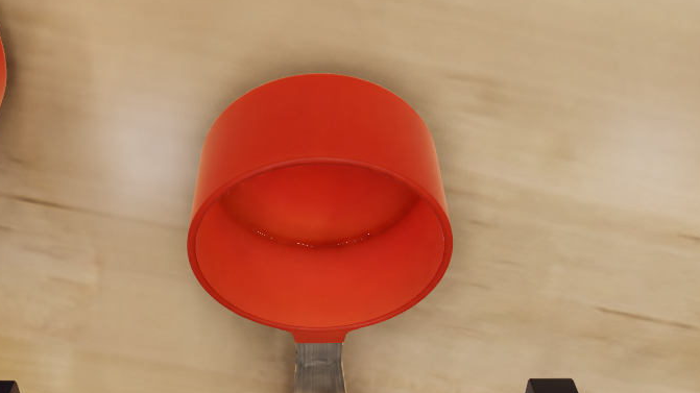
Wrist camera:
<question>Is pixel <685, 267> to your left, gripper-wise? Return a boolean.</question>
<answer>false</answer>
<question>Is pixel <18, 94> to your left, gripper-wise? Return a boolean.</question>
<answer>true</answer>
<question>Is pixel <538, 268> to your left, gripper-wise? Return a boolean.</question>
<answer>false</answer>
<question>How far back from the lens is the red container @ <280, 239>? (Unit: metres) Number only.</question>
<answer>0.213</answer>
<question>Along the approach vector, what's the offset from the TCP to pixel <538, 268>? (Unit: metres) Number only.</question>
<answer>0.075</answer>
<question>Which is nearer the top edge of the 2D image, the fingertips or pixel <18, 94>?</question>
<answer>pixel <18, 94></answer>
